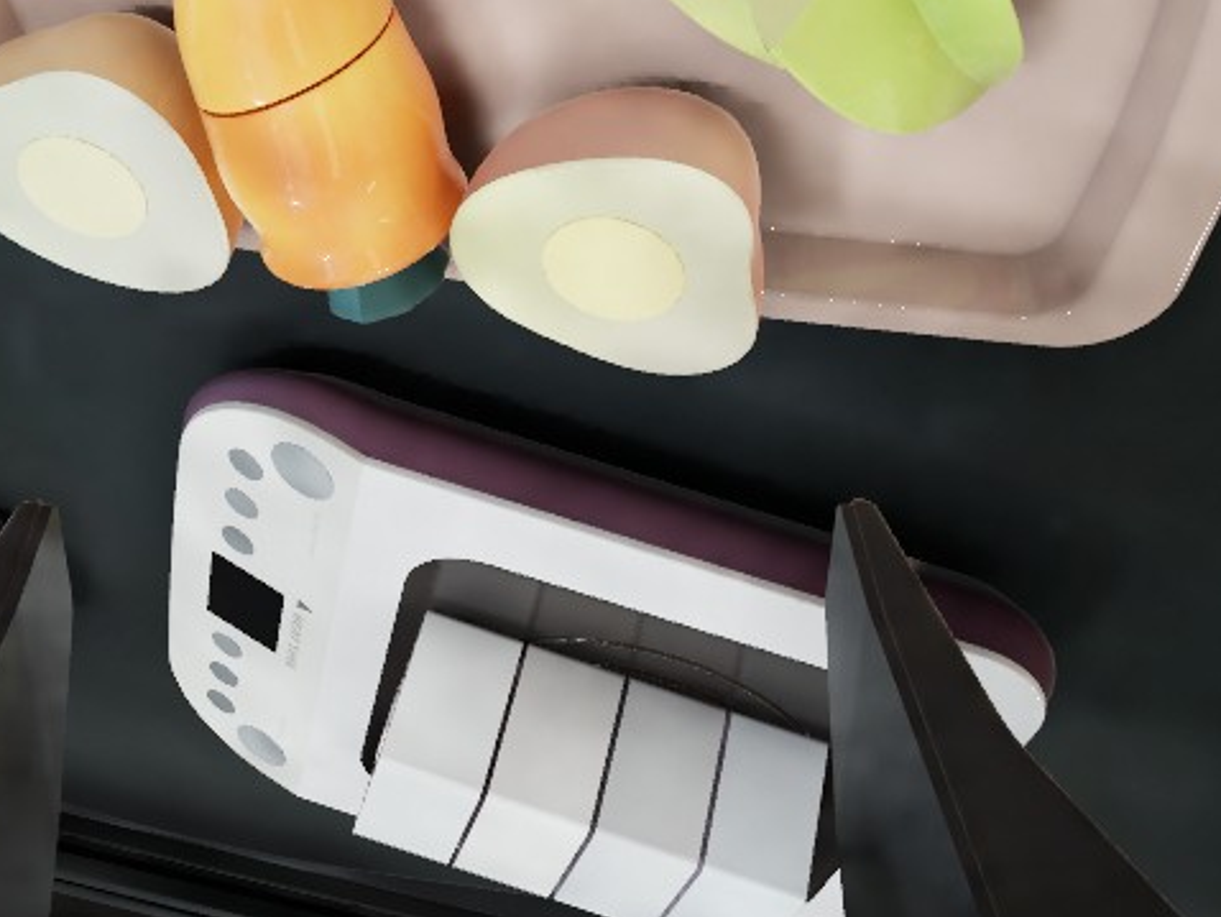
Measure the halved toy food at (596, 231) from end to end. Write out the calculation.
Actual size ≈ 4.9 cm
Opposite edges: (450, 231), (758, 231)
Size in pixels = 758 - 450 = 308 px
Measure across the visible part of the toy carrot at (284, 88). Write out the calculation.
Actual size ≈ 3.5 cm
Opposite edges: (201, 117), (413, 45)
Size in pixels = √((413 - 201)² + (117 - 45)²) = 224 px
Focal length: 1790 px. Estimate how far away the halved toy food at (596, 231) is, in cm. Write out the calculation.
Depth = focal length · actual size / size in pixels = 1790 · 4.9 / 308 = 28.5 cm
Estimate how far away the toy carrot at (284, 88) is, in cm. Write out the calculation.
Depth = focal length · actual size / size in pixels = 1790 · 3.5 / 224 = 28.0 cm
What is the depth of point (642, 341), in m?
0.294
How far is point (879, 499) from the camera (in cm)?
36.2
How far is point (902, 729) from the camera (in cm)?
12.6
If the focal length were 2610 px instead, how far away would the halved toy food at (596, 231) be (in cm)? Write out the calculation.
Depth = focal length · actual size / size in pixels = 2610 · 4.9 / 308 = 41.5 cm
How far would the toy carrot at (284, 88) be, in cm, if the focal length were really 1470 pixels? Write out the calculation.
Depth = focal length · actual size / size in pixels = 1470 · 3.5 / 224 = 23.0 cm
